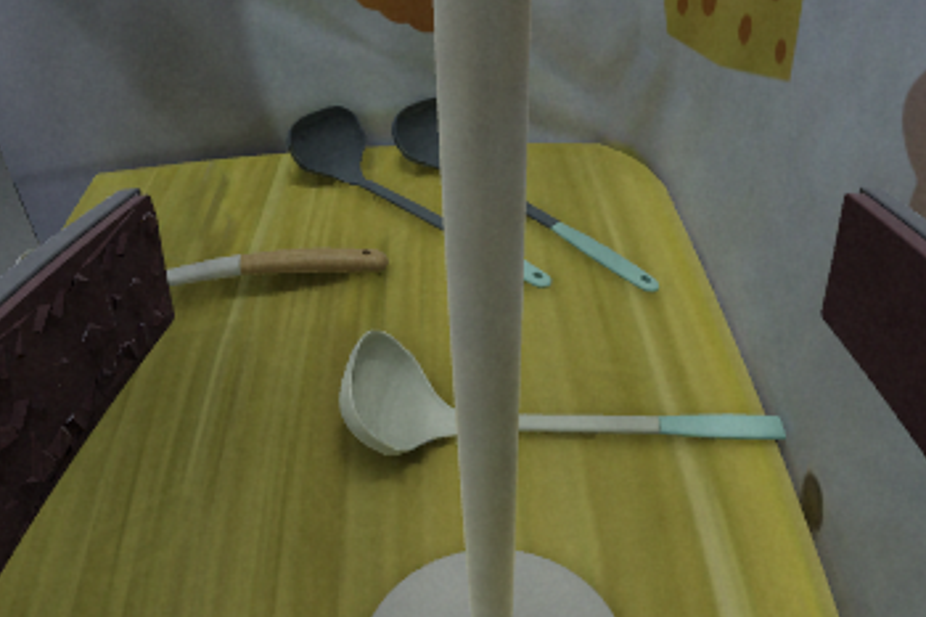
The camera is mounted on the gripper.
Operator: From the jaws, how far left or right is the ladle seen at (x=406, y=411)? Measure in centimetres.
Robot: 6.3 cm left to line up with the ladle seen at (x=406, y=411).
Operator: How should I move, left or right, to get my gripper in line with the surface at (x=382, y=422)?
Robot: Pretty sure it's left.
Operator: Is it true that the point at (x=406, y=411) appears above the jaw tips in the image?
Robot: Nope.
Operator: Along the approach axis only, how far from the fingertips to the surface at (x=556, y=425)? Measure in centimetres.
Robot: Approximately 29.4 cm.
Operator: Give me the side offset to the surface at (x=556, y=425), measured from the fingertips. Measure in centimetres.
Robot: Maybe 3.6 cm right.
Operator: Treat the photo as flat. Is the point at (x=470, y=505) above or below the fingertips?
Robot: The point at (x=470, y=505) appears below the fingertips in the photo.
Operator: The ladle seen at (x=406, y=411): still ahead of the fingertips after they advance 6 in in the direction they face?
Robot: Yep.
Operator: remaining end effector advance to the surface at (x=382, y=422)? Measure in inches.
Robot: About 11.7 in along the axis.
